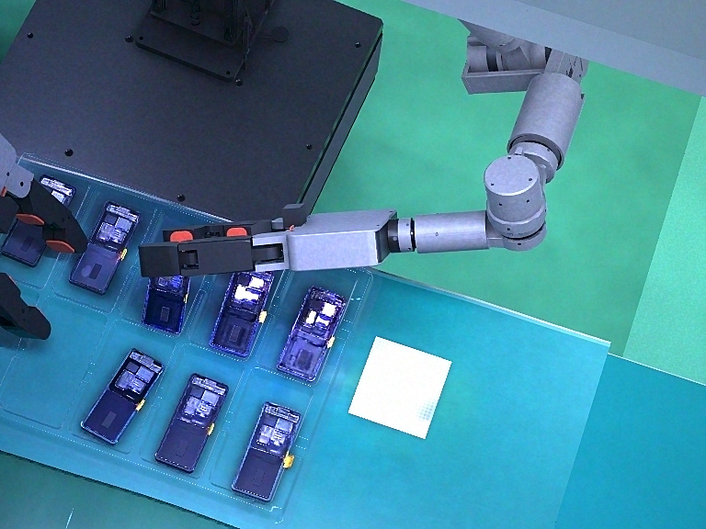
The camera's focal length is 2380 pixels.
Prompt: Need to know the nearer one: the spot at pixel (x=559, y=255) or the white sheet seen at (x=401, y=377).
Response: The white sheet seen at (x=401, y=377).

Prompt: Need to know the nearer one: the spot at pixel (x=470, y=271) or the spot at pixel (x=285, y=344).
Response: The spot at pixel (x=285, y=344).

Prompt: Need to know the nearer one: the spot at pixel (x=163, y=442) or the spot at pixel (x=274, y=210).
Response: The spot at pixel (x=163, y=442).

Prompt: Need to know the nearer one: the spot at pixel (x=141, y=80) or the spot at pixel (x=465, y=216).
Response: The spot at pixel (x=465, y=216).

